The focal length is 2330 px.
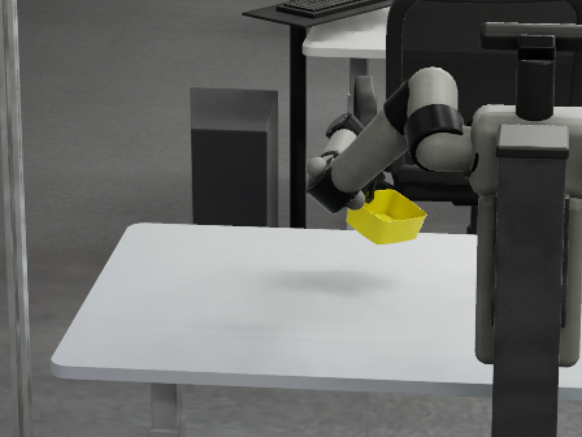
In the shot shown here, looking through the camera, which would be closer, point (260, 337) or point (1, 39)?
point (1, 39)

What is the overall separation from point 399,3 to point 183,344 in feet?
5.53

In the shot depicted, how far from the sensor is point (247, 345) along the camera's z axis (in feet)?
13.59

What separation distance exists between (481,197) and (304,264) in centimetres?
90.8

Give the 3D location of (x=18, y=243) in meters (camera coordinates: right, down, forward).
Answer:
(-0.471, 0.044, 4.031)

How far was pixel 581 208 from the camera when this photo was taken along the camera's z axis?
3666 mm

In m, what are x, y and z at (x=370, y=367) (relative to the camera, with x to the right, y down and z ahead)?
(0.139, 0.258, 4.041)

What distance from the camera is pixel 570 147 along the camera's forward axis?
143.16 inches

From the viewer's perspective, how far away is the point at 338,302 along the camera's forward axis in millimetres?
4352

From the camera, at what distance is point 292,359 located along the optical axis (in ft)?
13.37

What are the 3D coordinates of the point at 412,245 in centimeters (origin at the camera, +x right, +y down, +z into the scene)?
(24.4, 5.3, 466.8)

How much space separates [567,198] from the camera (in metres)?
3.64

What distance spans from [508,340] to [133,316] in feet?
3.05

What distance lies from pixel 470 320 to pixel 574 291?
0.57 metres

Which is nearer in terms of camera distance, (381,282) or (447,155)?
(447,155)

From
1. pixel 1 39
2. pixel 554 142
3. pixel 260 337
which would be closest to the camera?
pixel 554 142

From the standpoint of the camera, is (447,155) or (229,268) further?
(229,268)

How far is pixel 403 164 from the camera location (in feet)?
19.05

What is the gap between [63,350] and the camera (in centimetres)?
411.9

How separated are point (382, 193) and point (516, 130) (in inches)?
34.83

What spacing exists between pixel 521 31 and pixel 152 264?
118.6 centimetres

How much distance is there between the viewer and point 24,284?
4056mm

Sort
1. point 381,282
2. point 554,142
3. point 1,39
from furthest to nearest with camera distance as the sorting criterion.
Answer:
point 381,282, point 1,39, point 554,142
